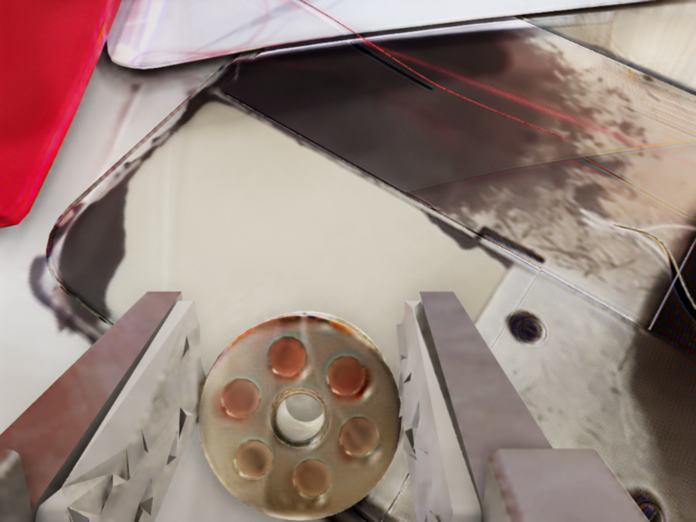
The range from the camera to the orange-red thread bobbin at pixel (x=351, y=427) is 7.9 cm.
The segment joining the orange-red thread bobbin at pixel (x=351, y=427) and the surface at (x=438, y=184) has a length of 6.2 cm.
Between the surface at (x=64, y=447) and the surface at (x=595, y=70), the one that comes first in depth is the surface at (x=64, y=447).
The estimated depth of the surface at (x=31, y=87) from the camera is 12.4 cm.
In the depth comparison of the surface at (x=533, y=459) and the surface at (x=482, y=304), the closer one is the surface at (x=533, y=459).
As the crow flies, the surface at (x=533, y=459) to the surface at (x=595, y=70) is 12.4 cm.
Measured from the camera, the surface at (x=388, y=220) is 12.2 cm away.
